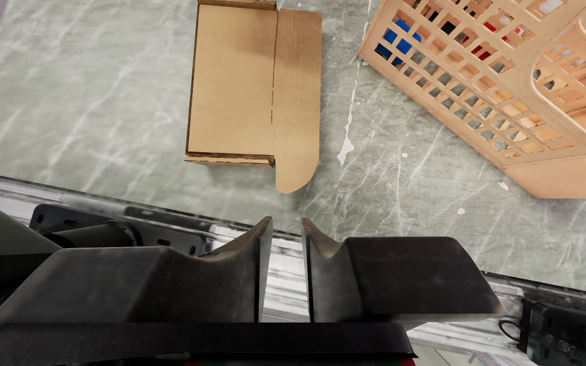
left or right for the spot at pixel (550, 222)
Right
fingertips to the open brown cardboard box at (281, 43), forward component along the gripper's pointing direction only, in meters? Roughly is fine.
Roughly 0.18 meters
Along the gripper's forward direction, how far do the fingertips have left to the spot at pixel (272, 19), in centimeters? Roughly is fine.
Roughly 20 centimeters
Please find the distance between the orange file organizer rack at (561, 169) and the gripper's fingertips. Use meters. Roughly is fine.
Roughly 0.31 meters
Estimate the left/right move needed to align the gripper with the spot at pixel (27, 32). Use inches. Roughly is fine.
Left by 14 inches
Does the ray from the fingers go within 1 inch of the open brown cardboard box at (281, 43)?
No
